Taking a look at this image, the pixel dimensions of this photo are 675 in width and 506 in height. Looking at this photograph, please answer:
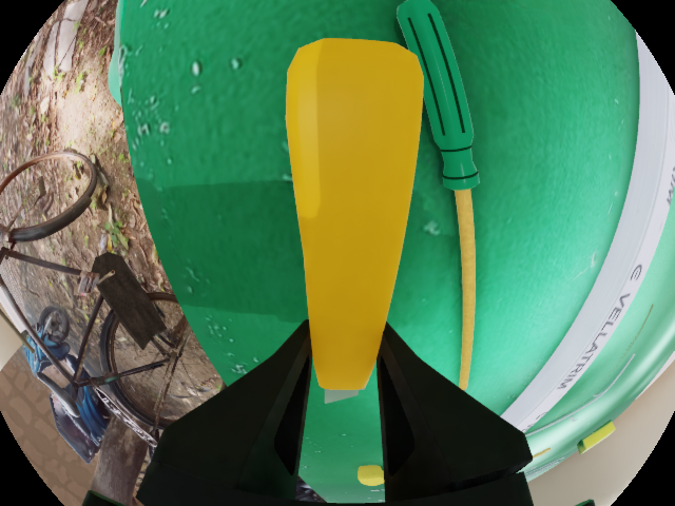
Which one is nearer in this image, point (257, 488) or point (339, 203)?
point (257, 488)

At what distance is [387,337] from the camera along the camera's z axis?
0.279 feet

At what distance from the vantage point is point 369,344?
0.093 meters

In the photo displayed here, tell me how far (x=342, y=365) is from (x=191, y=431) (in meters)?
0.072

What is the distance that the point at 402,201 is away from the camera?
2.58 inches

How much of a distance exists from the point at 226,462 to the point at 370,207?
0.066 metres

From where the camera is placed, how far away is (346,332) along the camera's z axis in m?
0.089

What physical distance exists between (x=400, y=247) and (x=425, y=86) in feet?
0.221

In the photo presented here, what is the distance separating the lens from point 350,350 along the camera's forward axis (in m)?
0.095

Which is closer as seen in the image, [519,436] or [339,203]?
[519,436]

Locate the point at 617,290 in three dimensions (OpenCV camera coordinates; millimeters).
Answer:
(212, 28, 108)

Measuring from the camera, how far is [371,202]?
2.59 inches

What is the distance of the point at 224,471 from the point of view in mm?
28

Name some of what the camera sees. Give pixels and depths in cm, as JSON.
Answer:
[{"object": "yellow utility knife", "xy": [354, 138], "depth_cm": 5.8}, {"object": "long white trim profile", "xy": [597, 307], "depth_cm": 12.8}]

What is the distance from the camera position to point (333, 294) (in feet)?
0.265

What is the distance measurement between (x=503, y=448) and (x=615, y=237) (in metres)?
0.208

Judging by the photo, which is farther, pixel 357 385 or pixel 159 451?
pixel 357 385

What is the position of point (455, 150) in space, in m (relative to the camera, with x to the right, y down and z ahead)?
(0.048, -0.042, 0.092)
